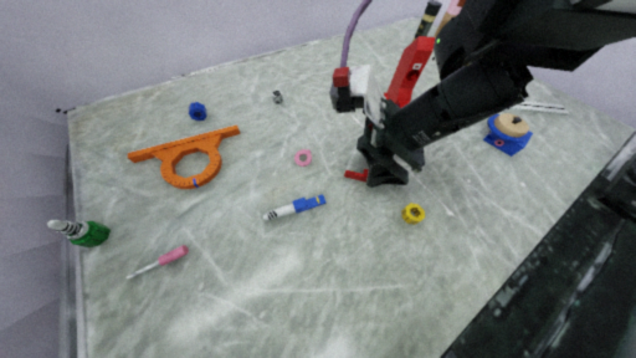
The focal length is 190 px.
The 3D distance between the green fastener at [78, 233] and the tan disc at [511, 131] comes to 0.73 metres.
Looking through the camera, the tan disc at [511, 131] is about 0.38 metres away.
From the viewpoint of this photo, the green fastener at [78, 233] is 0.25 metres away.
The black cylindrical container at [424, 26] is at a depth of 0.60 metres.
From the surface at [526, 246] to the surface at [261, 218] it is 0.43 metres.
